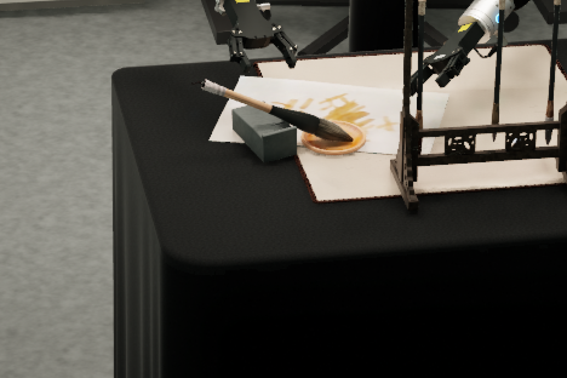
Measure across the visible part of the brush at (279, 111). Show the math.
Real size ≈ 25.4 cm
Edges: (204, 80), (352, 141)
Apparent size = √((352 − 204)² + (141 − 80)²) = 160 px
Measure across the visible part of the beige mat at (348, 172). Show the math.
Real size ≈ 13.9 cm
Edges: (301, 176), (391, 169)
Apparent size = √((391 − 301)² + (176 − 169)²) = 90 px
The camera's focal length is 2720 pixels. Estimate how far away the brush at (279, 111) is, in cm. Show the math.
Distance = focal length × real size / apparent size = 2720 × 25.4 / 160 = 431.8 cm
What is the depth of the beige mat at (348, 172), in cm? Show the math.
Distance = focal length × real size / apparent size = 2720 × 13.9 / 90 = 420.1 cm
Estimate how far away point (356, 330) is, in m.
3.971
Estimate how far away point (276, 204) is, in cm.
404.4
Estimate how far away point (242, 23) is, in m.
4.241
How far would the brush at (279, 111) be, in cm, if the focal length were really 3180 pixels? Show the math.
Distance = focal length × real size / apparent size = 3180 × 25.4 / 160 = 504.8 cm
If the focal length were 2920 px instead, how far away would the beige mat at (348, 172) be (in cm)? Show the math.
Distance = focal length × real size / apparent size = 2920 × 13.9 / 90 = 451.0 cm
